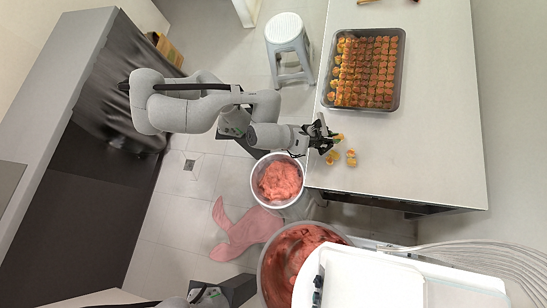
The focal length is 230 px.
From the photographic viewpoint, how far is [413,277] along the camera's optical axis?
536 mm

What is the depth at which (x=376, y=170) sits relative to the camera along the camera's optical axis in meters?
0.832

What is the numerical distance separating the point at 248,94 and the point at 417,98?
65.4 centimetres

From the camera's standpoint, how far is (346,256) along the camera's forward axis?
0.596m

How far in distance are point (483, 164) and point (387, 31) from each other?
2.037ft

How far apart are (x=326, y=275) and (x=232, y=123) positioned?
870 millimetres

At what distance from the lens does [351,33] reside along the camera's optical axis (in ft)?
3.267

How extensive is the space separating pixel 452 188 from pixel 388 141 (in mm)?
249

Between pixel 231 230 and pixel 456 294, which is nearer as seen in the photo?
pixel 456 294

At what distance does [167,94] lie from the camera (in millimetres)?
826

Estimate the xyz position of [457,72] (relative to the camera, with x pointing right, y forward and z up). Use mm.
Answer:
(707, 871, 313)

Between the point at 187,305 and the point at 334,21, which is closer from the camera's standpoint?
the point at 187,305

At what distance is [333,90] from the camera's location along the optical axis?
3.211 ft

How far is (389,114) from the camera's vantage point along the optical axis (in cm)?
88.6

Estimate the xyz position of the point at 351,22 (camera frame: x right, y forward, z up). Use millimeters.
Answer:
(367, 1070, 622)

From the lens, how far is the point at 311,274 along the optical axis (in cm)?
70.2
